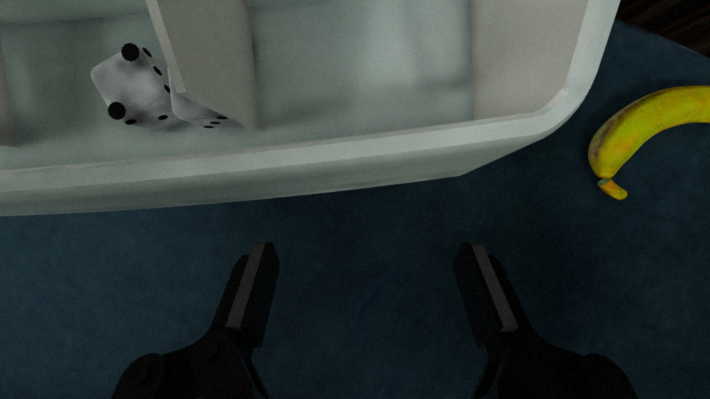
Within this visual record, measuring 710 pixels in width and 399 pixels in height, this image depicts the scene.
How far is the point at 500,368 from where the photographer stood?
78mm

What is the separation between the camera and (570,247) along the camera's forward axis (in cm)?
26.3

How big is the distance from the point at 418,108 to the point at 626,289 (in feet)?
1.15

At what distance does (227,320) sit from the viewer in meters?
0.09

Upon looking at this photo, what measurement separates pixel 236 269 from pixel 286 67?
0.08 metres

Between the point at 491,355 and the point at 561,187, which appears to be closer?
the point at 491,355

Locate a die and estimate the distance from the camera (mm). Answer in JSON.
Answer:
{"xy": [135, 100], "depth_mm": 55}

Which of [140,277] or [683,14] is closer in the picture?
[140,277]

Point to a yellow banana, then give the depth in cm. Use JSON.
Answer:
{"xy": [654, 116], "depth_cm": 22.0}

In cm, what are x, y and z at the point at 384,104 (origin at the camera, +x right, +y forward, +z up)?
(0.8, 6.8, 2.6)

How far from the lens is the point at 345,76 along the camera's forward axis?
0.222 feet

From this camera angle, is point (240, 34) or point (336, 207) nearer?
point (240, 34)

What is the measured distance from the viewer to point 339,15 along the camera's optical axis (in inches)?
2.62

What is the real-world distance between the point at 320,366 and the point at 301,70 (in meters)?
0.30

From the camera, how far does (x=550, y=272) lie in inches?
10.43

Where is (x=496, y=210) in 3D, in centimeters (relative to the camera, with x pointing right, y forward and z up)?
(14.5, 26.1, -1.2)

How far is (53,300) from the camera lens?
0.892ft

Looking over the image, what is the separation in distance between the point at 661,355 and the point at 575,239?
15.9cm

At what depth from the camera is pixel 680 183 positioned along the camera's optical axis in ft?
0.84
